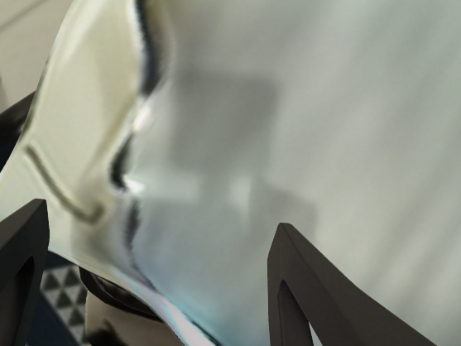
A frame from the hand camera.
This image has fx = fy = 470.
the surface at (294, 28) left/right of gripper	Right
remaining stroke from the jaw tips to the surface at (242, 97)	10.9 cm
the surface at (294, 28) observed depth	22.1 cm
